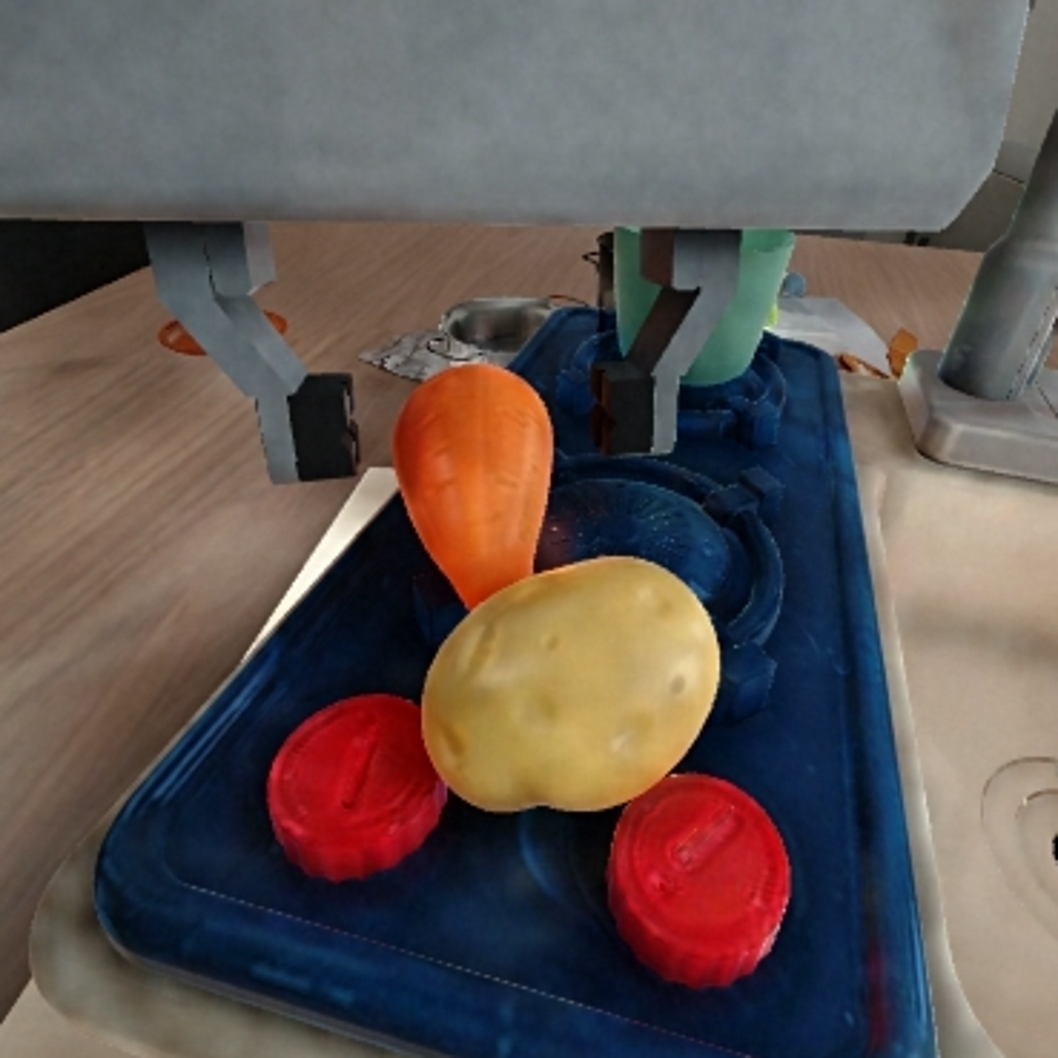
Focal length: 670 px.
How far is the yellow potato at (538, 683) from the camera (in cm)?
9.4
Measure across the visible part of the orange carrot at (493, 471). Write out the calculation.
True size ≈ 3.2 cm
Opposite edges: (410, 513), (552, 442)
Size in pixels = √((552 − 410)² + (513 − 442)²) = 159 px
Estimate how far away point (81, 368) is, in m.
0.42
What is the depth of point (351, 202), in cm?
10.3
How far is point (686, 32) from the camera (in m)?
0.11
